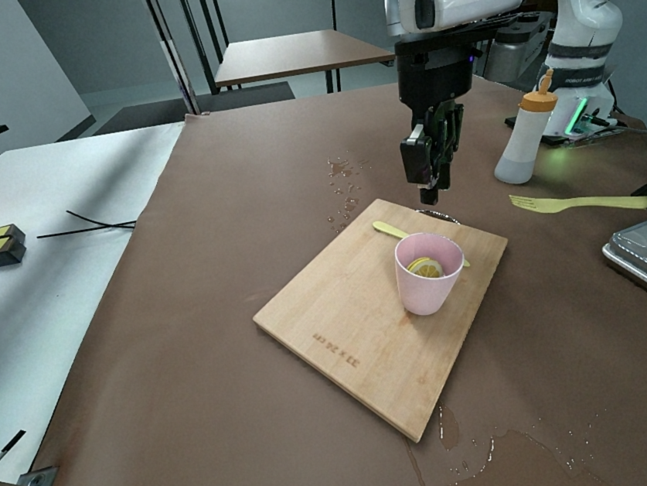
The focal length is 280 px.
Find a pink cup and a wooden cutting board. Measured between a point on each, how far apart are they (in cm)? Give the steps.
Pink cup: pixel (421, 297), depth ≈ 32.4 cm
Wooden cutting board: pixel (378, 350), depth ≈ 33.0 cm
Difference in the image plane ≈ 8.0 cm
Depth difference = 33.0 − 32.4 = 0.6 cm
Straight-line distance = √(difference in the image plane² + depth difference²) = √(8.0² + 0.6²) = 8.0 cm
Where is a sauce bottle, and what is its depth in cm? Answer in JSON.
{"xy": [525, 154], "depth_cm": 54.5}
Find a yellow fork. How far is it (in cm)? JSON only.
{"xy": [560, 206], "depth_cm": 31.3}
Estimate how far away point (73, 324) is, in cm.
43.6
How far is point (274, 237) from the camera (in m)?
0.528
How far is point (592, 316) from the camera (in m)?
0.355
